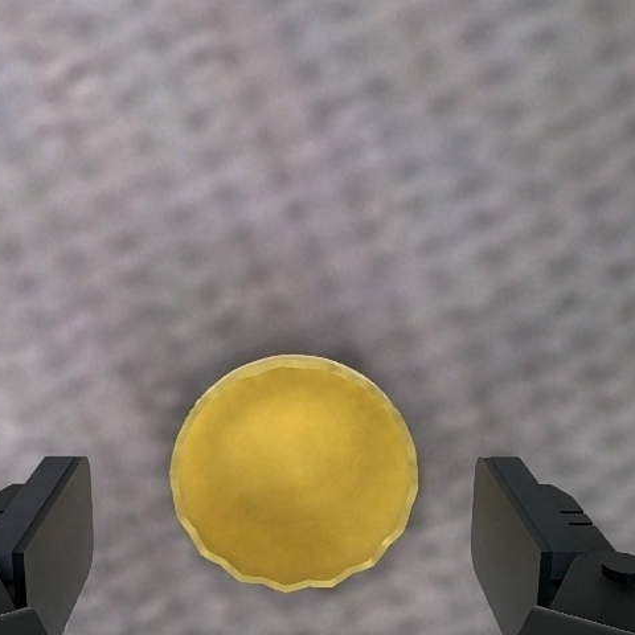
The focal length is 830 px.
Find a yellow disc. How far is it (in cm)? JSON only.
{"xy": [293, 429], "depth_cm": 17.3}
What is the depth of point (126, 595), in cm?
18.6
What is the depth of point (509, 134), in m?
0.16
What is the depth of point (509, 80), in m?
0.16
